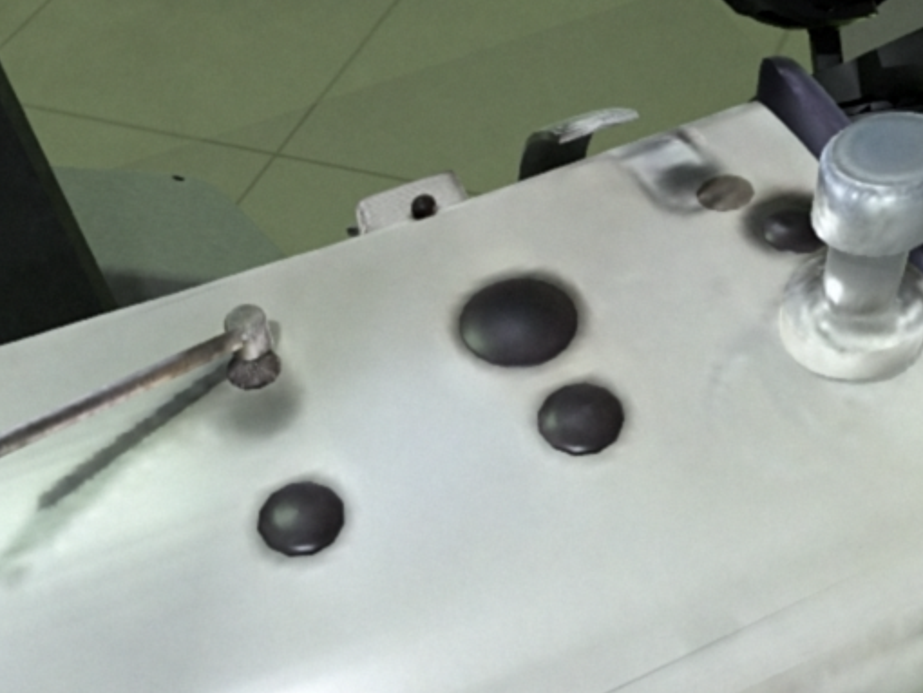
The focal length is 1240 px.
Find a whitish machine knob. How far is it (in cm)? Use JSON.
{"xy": [876, 218], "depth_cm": 12.7}
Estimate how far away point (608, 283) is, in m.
0.156
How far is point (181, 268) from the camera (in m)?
1.012
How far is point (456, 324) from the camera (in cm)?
15.5
